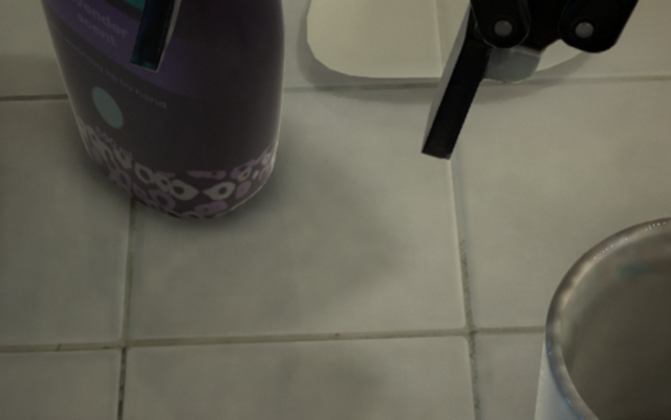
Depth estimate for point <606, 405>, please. 524 millimeters
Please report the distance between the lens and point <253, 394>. 555 millimeters
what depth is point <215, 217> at 603 millimeters
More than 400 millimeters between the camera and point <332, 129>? yes
